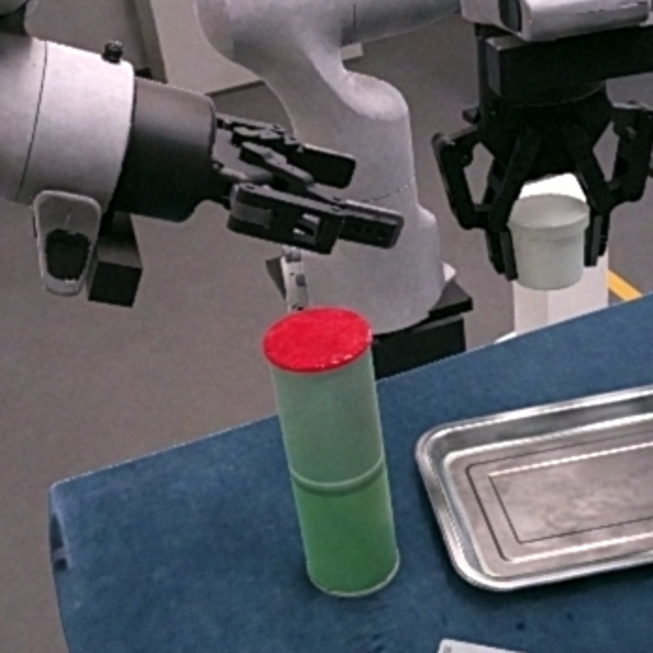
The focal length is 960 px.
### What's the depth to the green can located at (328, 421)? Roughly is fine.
61 cm.

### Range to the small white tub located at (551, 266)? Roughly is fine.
61 cm.

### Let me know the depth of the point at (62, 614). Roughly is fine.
72 cm.

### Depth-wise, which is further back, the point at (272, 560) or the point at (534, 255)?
The point at (272, 560).

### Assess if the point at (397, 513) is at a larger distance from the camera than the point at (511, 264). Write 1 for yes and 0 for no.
1

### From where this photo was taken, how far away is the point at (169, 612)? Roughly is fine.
70 cm.

